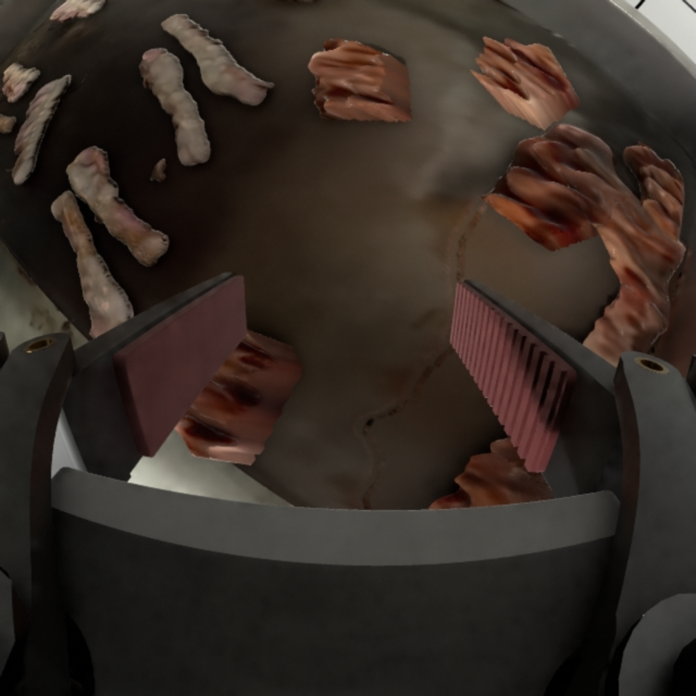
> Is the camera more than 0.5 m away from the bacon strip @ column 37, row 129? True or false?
False
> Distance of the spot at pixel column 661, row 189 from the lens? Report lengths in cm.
20.1 cm
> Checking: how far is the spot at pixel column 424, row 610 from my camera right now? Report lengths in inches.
0.7 in
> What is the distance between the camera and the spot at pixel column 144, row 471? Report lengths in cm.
23.2 cm
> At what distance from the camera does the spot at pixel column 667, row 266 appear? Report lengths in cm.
20.7 cm
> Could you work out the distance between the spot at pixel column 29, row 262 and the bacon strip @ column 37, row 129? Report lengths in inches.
5.7 in
